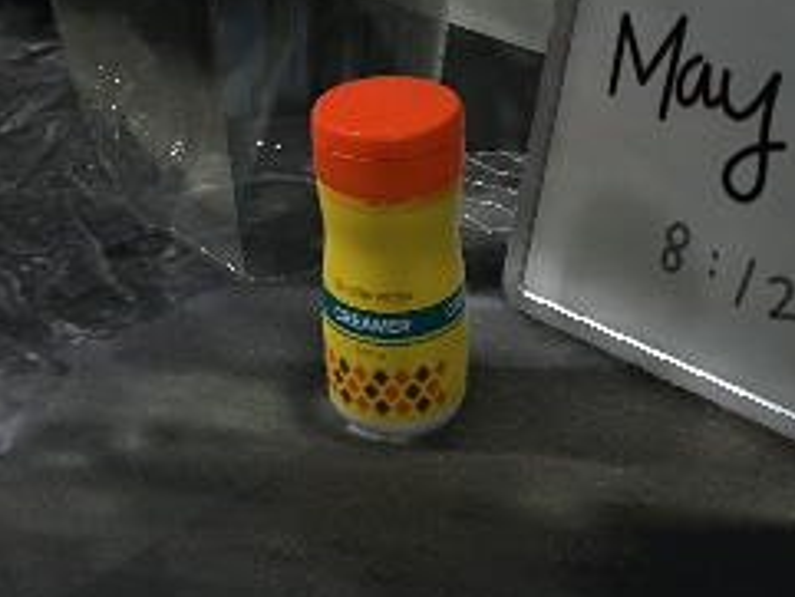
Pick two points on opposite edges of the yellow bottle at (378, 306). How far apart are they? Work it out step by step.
Physical span ≈ 7.0 cm
Edges: (323, 309), (468, 303)
Span in pixels = √((468 - 323)² + (309 - 303)²) = 145 px
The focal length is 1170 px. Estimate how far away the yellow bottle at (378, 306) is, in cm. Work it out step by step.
Depth = focal length × physical span / span in pixels = 1170 × 7.0 / 145 = 56.5 cm
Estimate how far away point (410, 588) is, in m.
0.503
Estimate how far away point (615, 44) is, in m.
0.614
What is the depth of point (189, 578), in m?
0.513
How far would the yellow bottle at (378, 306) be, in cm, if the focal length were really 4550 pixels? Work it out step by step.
Depth = focal length × physical span / span in pixels = 4550 × 7.0 / 145 = 219.7 cm
